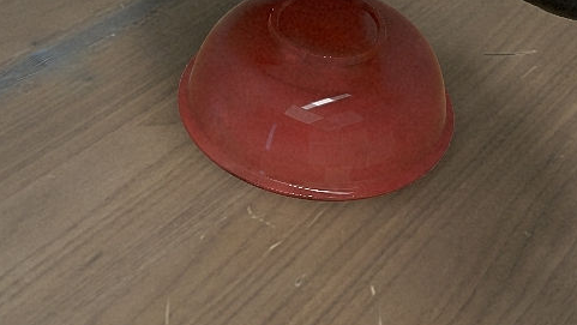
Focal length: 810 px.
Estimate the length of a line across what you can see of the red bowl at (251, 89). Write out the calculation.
Actual size ≈ 15.3 cm
Opposite edges: (177, 92), (447, 92)
Size in the image = 447 - 177 = 270 px
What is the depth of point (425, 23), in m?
0.543
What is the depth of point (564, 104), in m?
0.498
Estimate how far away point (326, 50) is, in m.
0.421
